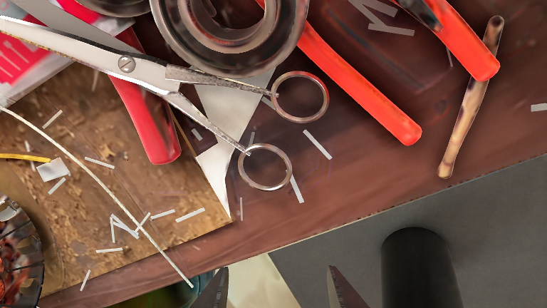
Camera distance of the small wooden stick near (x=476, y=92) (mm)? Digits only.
185

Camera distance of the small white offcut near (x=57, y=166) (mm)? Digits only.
251

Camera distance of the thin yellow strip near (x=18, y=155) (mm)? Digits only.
253

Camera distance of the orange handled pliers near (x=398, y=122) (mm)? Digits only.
188

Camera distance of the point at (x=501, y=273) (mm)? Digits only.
816

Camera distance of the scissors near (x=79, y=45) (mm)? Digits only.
195

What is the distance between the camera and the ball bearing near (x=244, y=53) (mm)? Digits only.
178

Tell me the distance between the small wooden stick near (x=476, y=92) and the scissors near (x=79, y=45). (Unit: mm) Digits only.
177

